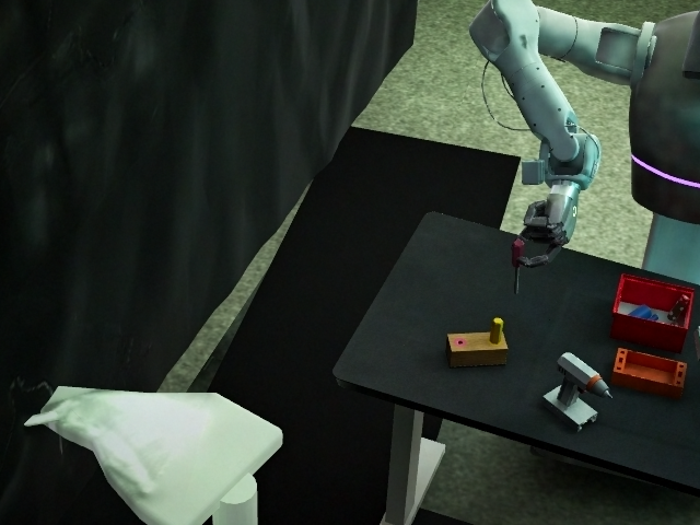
What distance separates the drill @ column 567, row 411 from the camera?
Answer: 8.5 feet
Checking: how far is the tool block @ column 489, row 352 from my camera right now?
Answer: 8.9 feet
Of the spot at pixel column 423, row 501 and the case @ column 671, row 385, which one is farther from the camera?
Answer: the spot at pixel column 423, row 501
How far apart are the drill @ column 567, row 411 and the case @ column 671, row 385 in real space, point to point?
Answer: 0.7 feet
From this vantage point, how far off is the spot at pixel column 522, row 361?
Answer: 9.0 feet
how far is it the spot at pixel column 289, row 454 to the tool block @ column 489, row 352
Answer: 3.2 feet
